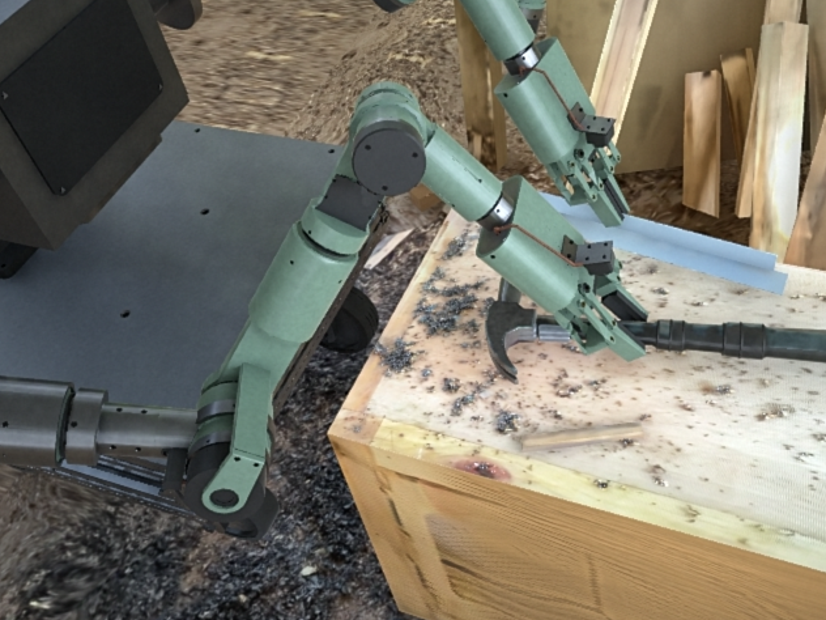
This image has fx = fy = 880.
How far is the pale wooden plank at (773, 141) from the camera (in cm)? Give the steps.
Actual size ≈ 7.2 cm
Opposite edges: (755, 140), (800, 143)
Size in pixels = sqrt((800 - 755)^2 + (143 - 140)^2) = 45 px
Depth = focal length * actual size / size in pixels = 880 * 7.2 / 45 = 140.8 cm
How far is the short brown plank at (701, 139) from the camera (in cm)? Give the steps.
Actual size ≈ 25.6 cm
Opposite edges: (700, 211), (703, 71)
Size in pixels = sqrt((703 - 700)^2 + (211 - 71)^2) = 140 px
Depth = focal length * actual size / size in pixels = 880 * 25.6 / 140 = 160.9 cm
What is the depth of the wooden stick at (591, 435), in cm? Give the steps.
Actual size ≈ 11.6 cm
Opposite edges: (521, 444), (642, 429)
Size in pixels = sqrt((642 - 521)^2 + (444 - 429)^2) = 122 px
Depth = focal length * actual size / size in pixels = 880 * 11.6 / 122 = 83.7 cm
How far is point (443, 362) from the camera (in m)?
0.927
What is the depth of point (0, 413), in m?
0.713
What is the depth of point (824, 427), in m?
0.827
